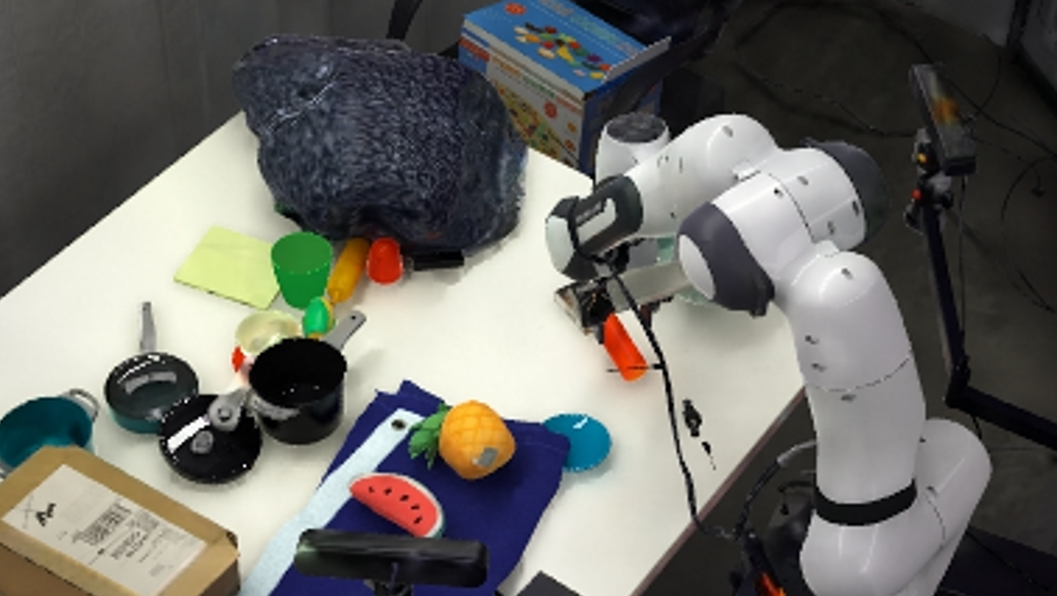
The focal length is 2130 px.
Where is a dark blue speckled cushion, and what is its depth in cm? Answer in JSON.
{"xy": [440, 141], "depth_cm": 281.0}
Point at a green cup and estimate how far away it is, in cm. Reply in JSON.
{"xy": [297, 264], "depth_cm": 276.7}
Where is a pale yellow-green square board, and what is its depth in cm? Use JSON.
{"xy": [222, 256], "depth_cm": 279.7}
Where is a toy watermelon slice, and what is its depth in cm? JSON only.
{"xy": [376, 488], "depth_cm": 248.7}
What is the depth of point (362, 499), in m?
2.49
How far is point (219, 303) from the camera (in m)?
2.75
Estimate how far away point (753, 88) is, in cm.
435.9
